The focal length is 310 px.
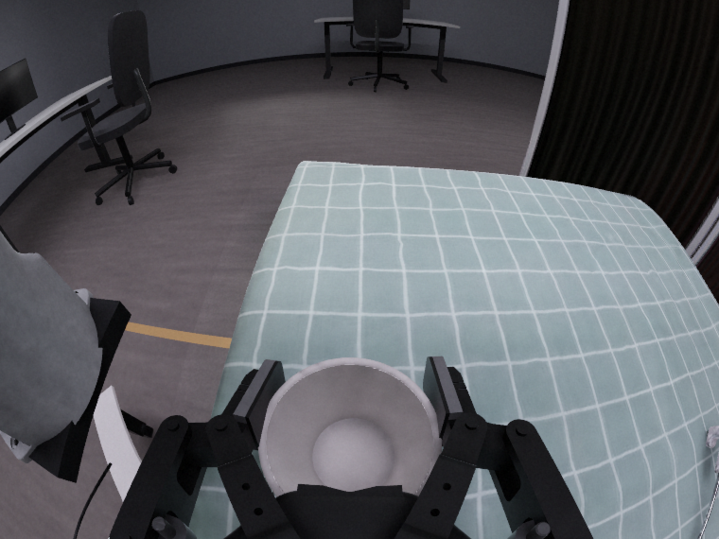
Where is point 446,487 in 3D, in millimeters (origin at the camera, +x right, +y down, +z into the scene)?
(25, 62, 71)

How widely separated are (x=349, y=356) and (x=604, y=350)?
0.231 m

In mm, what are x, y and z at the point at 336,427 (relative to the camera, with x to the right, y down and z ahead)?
(-15, 101, 181)

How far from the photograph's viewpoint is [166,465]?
7.3 cm

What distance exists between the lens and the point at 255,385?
0.115m

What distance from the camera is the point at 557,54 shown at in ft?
1.491

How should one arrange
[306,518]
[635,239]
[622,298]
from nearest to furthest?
[306,518]
[622,298]
[635,239]

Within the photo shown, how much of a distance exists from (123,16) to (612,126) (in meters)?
2.066

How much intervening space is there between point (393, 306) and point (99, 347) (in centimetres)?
25.9

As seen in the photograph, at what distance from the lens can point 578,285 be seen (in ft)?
0.877

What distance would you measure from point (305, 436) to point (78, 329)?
0.207 m

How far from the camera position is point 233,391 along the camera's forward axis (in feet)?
0.660

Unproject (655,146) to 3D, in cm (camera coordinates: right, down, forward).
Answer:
(61.8, -25.8, 40.6)

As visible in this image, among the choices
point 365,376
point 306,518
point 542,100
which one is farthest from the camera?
point 542,100

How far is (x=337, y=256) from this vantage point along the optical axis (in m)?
0.292

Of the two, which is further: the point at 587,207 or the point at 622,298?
the point at 587,207

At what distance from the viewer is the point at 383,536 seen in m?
0.061

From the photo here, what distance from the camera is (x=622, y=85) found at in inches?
15.49

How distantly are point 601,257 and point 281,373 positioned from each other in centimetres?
36.5

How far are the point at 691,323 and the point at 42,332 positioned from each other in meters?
0.639

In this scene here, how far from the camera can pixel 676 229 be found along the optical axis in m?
0.443

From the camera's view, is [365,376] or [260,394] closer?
[260,394]

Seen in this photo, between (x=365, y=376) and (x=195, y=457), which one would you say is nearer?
(x=195, y=457)
